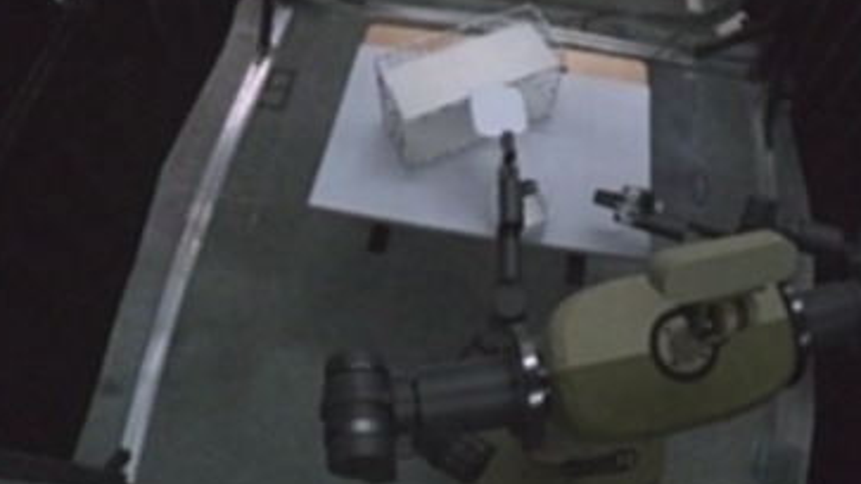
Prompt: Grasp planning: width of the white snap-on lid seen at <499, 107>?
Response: 0.4 ft.

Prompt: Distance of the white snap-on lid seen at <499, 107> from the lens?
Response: 4.2 ft.

